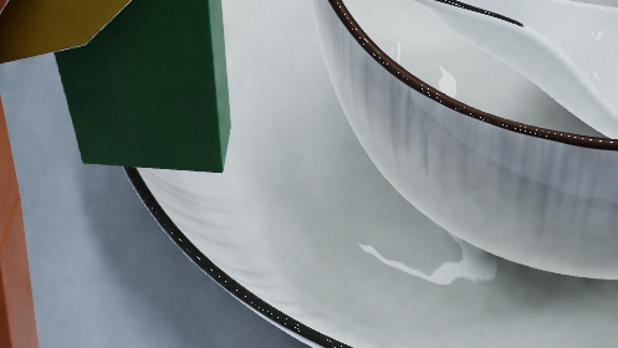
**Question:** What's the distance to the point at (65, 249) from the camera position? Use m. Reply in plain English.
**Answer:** From the lens, the point at (65, 249) is about 0.324 m away.

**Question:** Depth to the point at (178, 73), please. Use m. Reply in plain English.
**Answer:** Looking through the camera, the point at (178, 73) is about 0.157 m away.

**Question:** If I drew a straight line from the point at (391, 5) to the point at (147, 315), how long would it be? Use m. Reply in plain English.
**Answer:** The segment joining the point at (391, 5) and the point at (147, 315) has a length of 0.080 m.

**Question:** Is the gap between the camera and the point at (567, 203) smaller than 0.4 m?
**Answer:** yep

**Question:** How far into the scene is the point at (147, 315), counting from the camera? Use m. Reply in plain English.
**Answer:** Along the camera's viewing axis, the point at (147, 315) is 0.313 m out.

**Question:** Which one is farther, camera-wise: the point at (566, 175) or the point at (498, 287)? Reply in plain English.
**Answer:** Of the point at (566, 175) and the point at (498, 287), the more remote from the camera is the point at (498, 287).

